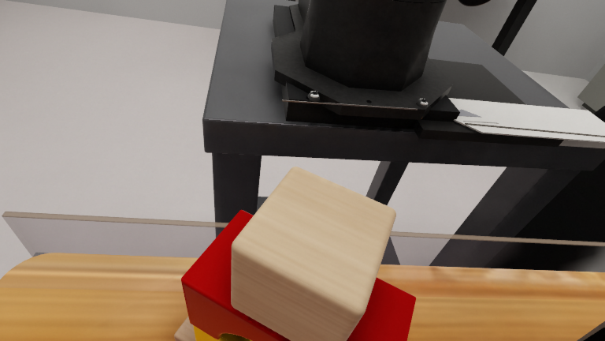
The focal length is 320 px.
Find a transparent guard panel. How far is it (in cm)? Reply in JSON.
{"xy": [87, 218], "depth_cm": 15.0}
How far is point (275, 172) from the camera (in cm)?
124.7
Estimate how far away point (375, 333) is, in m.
0.08
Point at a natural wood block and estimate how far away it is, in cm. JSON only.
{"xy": [310, 296], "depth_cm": 6.2}
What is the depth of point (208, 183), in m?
1.15
